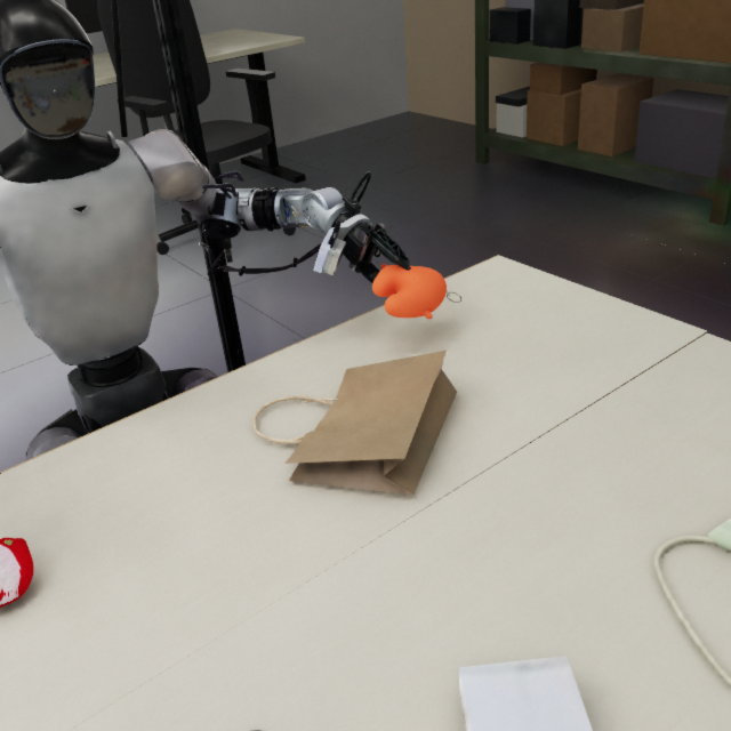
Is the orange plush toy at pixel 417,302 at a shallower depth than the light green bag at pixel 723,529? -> Nope
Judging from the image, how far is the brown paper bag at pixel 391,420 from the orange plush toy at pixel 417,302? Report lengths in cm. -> 24.8
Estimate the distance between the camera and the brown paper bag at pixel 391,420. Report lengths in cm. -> 89.4
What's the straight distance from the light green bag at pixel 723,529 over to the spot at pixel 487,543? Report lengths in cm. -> 22.6
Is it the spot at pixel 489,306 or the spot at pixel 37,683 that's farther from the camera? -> spot at pixel 489,306
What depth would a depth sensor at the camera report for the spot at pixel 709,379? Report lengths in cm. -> 99.9
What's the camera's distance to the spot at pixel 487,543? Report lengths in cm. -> 78.4
